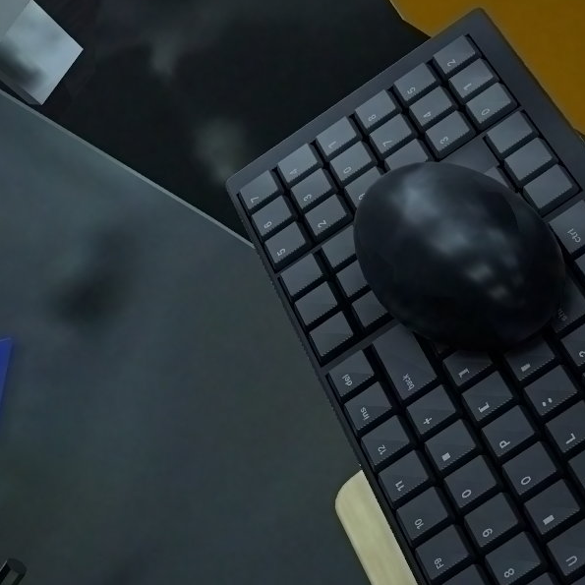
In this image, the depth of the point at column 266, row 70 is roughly 110.2cm.
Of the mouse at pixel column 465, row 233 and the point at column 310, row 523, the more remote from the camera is the point at column 310, row 523.
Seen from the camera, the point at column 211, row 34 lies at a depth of 115.5cm.
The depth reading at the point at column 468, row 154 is 77.8cm.
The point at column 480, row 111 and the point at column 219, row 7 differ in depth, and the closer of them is the point at column 480, row 111.
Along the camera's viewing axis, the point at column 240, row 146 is 107.5cm out.
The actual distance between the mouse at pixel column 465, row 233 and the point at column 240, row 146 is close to 39.4cm.
